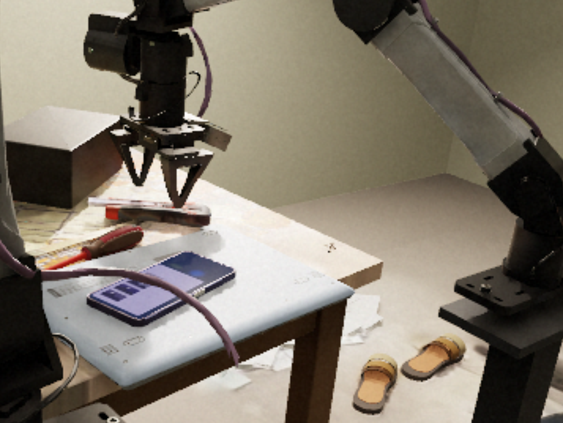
Range to the surface at column 305, row 346? A rough figure will do. Write numbers in words.
Answer:
Forty-one inches
how far away is the surface at column 262, row 319 from the camera in this shot
A rough figure will do. Write numbers in words.
Answer:
Thirty-two inches
If I'm looking through this camera, how far away is the surface at column 48, row 415? A rough figure will do. Write numbers in words.
Answer:
Twenty-seven inches
What depth does the camera see the utility knife at column 147, row 209 at? A rough figure will do. Write numbers in words.
Answer:
Forty-one inches
